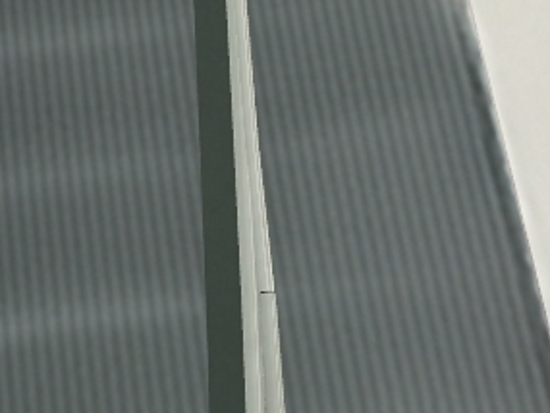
1. If you measured straight from the long thin strips at (x=246, y=329) to the spot at (x=10, y=82) with a ruler, what would you get?
4.7 in
2. If you measured straight from the spot at (x=126, y=76) to the spot at (x=431, y=85) with a ruler, what would you get?
1.8 in
3. If you measured straight from the spot at (x=153, y=132) to the spot at (x=47, y=396) with a ruler, what would you get?
1.6 in
4. If you measured straight from the spot at (x=342, y=232) to the spot at (x=396, y=280) with a ruler, what would you get?
0.4 in
5. Estimate the distance from the camera to the spot at (x=47, y=396).
7.5 in
6. What distance separates the long thin strips at (x=246, y=329) from the camera?
3.9 in
7. Need depth of the spot at (x=342, y=232) from the camera.
7.9 in
8. how far away is the spot at (x=10, y=82) from the camera in this shot
8.2 in
